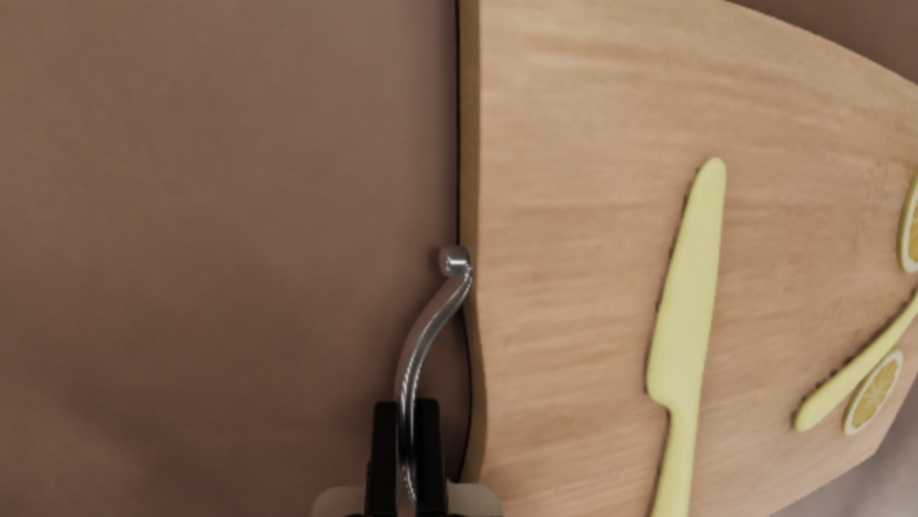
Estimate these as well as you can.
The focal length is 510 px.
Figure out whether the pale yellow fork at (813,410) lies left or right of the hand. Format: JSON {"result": "right"}
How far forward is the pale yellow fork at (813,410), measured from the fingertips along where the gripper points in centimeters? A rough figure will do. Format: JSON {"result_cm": 2}
